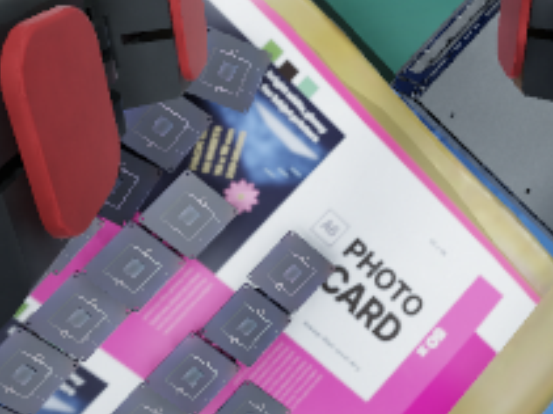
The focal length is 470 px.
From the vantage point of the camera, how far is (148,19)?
124 mm

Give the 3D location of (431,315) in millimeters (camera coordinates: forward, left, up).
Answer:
(322, -106, -67)

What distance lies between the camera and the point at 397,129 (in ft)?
0.92

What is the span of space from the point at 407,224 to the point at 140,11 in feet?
0.73

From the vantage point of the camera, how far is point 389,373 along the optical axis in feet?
1.09

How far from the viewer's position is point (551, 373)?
13.51 inches

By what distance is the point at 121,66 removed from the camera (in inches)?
5.06

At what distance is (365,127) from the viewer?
0.28m

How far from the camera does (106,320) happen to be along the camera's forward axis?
0.31 meters

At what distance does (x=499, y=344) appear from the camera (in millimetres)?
332

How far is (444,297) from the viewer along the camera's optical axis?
318mm

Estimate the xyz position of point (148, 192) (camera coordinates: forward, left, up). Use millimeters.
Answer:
(281, 64, 13)

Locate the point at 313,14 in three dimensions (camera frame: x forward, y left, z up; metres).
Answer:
(0.253, -0.022, 0.111)
